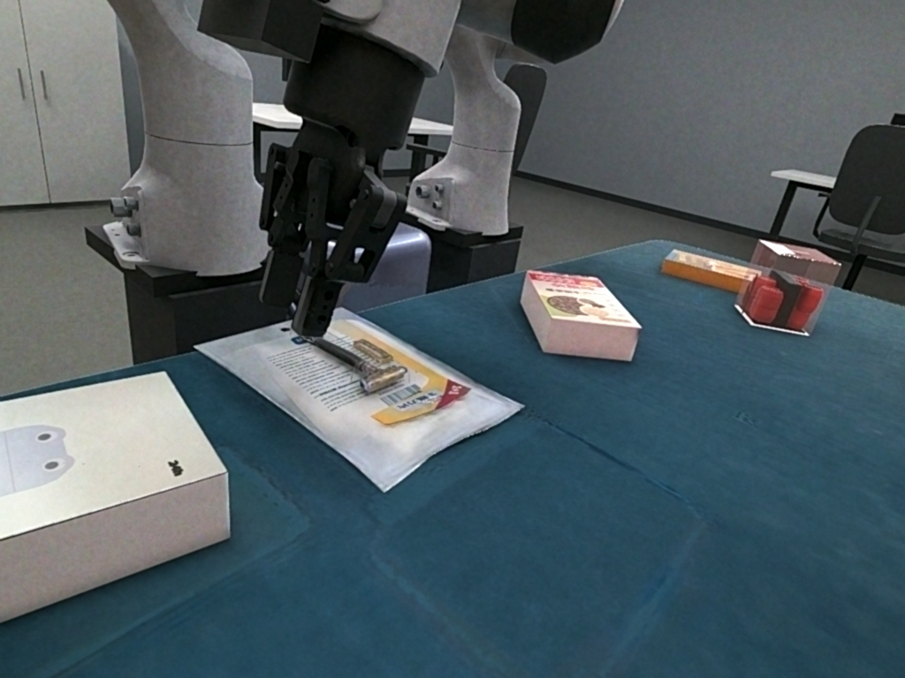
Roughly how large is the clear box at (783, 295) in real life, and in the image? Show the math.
Physical size ≈ 12.7 cm
Edges: (771, 328), (802, 247)
Size in the image = √((802 - 771)² + (328 - 247)²) = 87 px
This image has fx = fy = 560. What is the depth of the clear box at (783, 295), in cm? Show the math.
Depth = focal length × physical size / size in the image = 560 × 12.7 / 87 = 81.7 cm
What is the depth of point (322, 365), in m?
0.500
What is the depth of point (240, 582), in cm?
29.5
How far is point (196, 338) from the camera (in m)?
0.644
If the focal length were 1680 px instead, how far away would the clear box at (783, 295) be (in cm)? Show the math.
Depth = focal length × physical size / size in the image = 1680 × 12.7 / 87 = 245.2 cm
